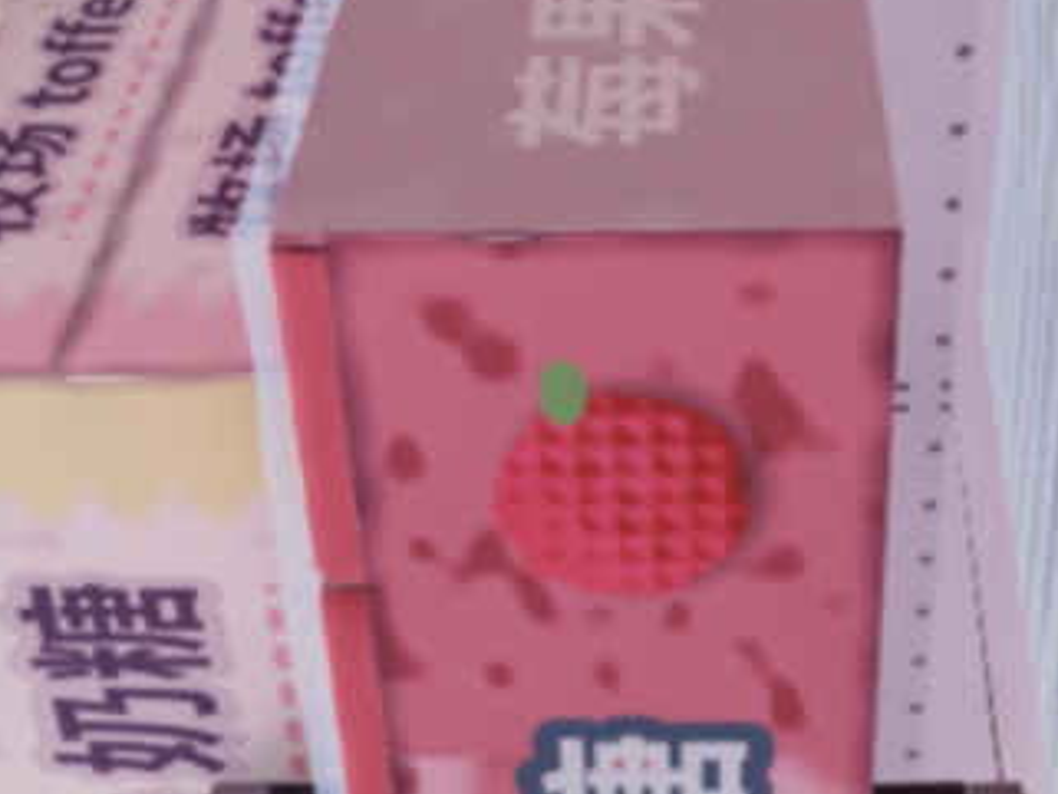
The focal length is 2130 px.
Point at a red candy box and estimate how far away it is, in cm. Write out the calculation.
Pixel: (614, 258)
Edges: (241, 293), (899, 293)
Size in pixels = 899 - 241 = 658 px
Actual size ≈ 4.3 cm
Depth = focal length · actual size / size in pixels = 2130 · 4.3 / 658 = 13.9 cm
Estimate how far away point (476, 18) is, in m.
0.151
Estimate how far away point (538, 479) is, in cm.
13.8
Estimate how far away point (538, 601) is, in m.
0.144
